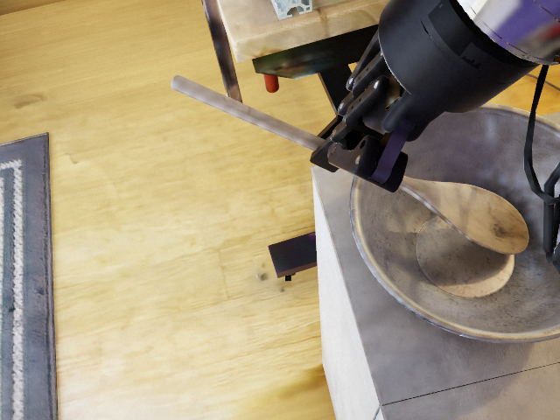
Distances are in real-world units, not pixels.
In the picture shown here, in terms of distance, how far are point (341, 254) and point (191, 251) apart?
0.91 meters

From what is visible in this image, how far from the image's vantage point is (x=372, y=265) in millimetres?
370

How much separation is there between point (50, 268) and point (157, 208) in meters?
0.30

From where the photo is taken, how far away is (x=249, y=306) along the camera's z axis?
1239 mm

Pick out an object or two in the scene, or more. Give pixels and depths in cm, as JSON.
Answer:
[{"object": "wooden spoon", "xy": [473, 220], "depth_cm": 41.8}]

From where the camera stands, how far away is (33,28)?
5.877ft

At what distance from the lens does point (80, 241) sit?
136.6 centimetres

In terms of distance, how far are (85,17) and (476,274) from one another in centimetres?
173.4

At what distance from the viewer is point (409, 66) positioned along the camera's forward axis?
257 millimetres

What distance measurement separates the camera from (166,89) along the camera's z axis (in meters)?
1.60

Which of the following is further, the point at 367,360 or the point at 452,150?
the point at 452,150

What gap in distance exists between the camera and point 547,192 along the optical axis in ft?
0.93

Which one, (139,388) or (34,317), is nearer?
(139,388)

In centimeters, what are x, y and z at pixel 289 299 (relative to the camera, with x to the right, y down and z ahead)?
(2.1, 20.8, 123.9)

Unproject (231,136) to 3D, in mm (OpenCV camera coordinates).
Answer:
(-136, -207, 1492)

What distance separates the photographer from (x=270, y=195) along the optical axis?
1.38 meters

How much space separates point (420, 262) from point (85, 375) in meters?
0.98

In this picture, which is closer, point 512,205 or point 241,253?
point 512,205
